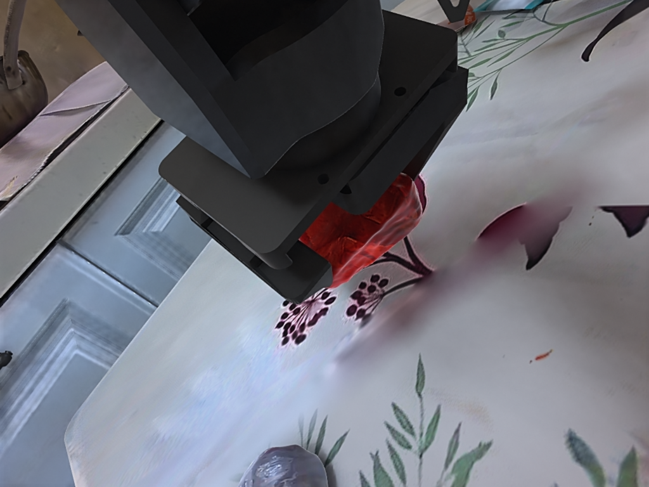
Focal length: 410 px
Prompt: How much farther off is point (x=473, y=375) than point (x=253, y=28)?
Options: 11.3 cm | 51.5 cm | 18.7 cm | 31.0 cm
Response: 11.3 cm

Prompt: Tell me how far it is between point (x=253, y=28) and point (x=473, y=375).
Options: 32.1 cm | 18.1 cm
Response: 18.1 cm

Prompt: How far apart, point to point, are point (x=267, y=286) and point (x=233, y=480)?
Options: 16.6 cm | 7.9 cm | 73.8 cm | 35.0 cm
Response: 16.6 cm

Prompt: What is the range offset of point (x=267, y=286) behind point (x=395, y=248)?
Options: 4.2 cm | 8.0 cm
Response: 8.0 cm

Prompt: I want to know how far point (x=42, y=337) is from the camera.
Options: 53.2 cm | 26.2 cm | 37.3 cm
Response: 53.2 cm

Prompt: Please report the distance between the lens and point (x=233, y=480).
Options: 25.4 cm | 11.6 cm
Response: 25.4 cm

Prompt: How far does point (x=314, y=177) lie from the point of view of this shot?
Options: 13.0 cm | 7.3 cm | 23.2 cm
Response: 13.0 cm

